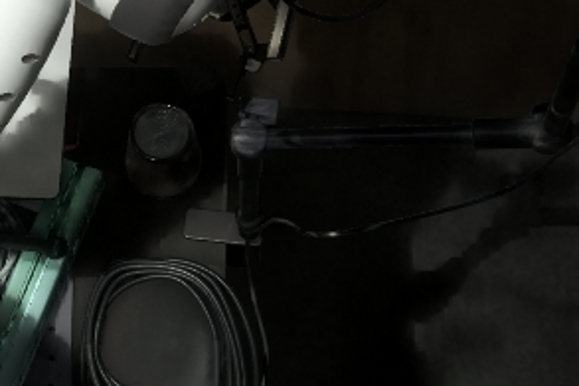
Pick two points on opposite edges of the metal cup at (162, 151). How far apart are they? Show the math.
Physical size: about 7.0 cm
Edges: (126, 151), (203, 151)
Apparent size = 203 - 126 = 77 px
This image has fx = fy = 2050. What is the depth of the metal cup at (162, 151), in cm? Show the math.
Distance from the camera = focal length * physical size / apparent size = 2050 * 7.0 / 77 = 186.4 cm
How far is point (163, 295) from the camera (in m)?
1.79
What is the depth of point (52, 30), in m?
1.28
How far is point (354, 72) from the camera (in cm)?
269.3
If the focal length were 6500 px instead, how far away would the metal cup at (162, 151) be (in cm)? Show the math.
Distance from the camera = focal length * physical size / apparent size = 6500 * 7.0 / 77 = 590.9 cm
